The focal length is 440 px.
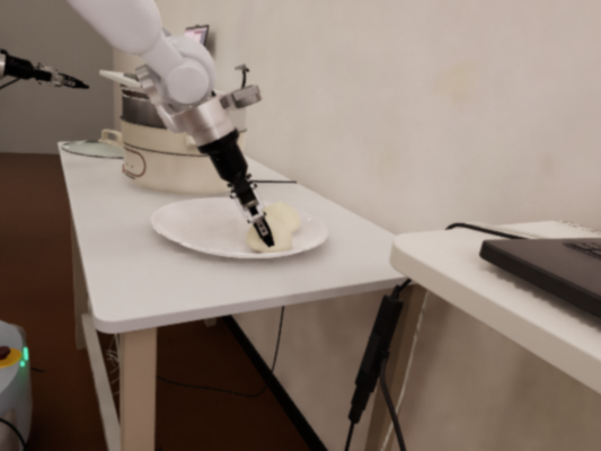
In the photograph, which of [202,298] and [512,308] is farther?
[202,298]

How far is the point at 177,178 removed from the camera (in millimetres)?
1005

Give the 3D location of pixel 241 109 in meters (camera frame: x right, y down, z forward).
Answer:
(-0.140, -0.276, 1.056)

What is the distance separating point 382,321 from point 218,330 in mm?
1419

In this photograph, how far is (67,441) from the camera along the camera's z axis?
4.080ft

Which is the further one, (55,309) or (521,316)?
(55,309)

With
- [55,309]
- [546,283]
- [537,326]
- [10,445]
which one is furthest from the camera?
[55,309]

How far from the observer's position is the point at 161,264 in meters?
0.657

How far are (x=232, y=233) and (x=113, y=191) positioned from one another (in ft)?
1.197

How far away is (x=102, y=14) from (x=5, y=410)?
845 millimetres

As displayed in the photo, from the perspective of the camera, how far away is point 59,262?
2.297 metres

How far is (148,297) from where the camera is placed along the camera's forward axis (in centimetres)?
56.1

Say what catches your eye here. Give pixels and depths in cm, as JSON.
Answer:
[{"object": "clear glass lid", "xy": [100, 147], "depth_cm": 136.5}, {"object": "cream electric pot", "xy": [152, 178], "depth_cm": 100.8}]

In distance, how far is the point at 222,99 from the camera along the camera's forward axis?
0.644 m

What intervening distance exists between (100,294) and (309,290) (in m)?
0.272

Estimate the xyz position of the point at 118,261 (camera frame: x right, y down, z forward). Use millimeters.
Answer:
(-266, 52, 652)

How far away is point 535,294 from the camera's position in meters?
0.351

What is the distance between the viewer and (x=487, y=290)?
1.145 feet
